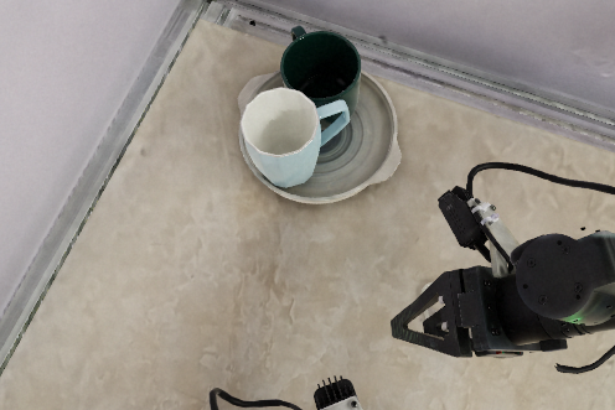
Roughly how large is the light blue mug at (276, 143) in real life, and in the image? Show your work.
Real size ~ 9.9 cm
Edge pixels: (258, 169), (308, 98)
Size in the image = sqrt((308 - 258)**2 + (169 - 98)**2) = 87 px
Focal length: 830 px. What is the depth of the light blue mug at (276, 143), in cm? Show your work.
Distance from the camera = focal length * real size / size in the image = 830 * 9.9 / 87 = 94.4 cm
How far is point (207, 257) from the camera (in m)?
0.94
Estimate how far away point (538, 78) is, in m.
1.06
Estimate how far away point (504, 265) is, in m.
0.67
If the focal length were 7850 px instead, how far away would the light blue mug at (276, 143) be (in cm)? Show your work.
Distance from the camera = focal length * real size / size in the image = 7850 * 9.9 / 87 = 893.3 cm
